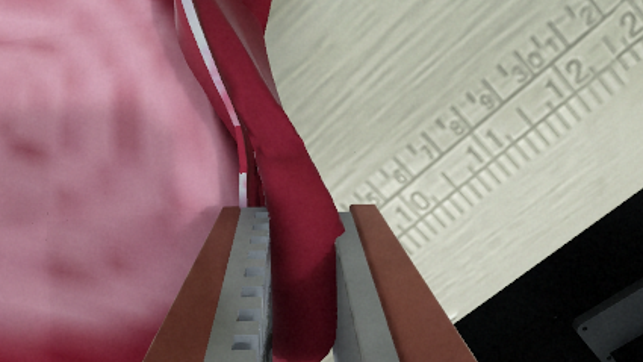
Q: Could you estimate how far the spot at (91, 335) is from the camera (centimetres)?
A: roughly 7.4 cm
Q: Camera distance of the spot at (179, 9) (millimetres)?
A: roughly 83 mm
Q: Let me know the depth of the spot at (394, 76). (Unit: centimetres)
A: roughly 13.0 cm
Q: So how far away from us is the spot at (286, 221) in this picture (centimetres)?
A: roughly 6.2 cm
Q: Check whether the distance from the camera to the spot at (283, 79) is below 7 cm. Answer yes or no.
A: no
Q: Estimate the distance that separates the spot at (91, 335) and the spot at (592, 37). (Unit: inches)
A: roughly 5.1 in
